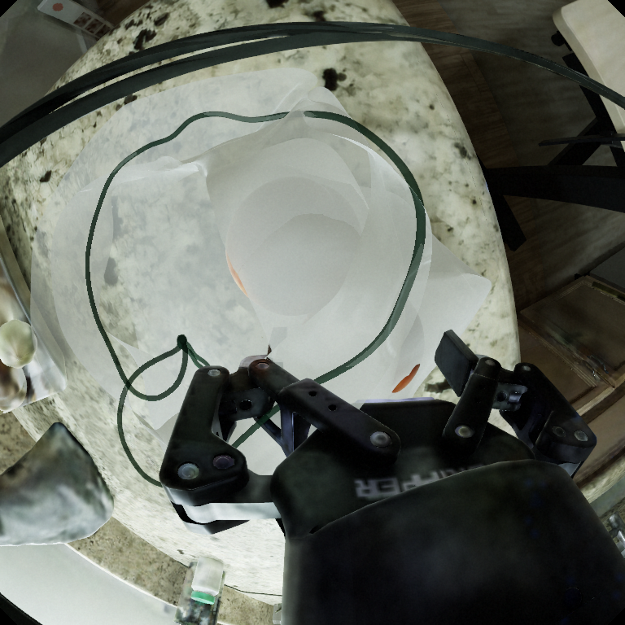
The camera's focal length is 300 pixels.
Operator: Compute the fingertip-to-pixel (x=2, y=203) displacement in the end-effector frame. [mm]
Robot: Left: 330 mm, up: 116 mm and forward: 35 mm.
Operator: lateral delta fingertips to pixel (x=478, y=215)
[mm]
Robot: Right: 80 mm.
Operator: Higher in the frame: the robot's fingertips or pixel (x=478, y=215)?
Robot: Pixel (x=478, y=215).
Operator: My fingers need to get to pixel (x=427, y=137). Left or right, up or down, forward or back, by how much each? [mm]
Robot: Right: 42 mm, up: 121 mm and forward: 21 mm.
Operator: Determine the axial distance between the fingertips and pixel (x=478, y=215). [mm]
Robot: 21 mm.
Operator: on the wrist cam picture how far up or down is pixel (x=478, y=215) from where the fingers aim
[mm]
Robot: Up: 74 mm.
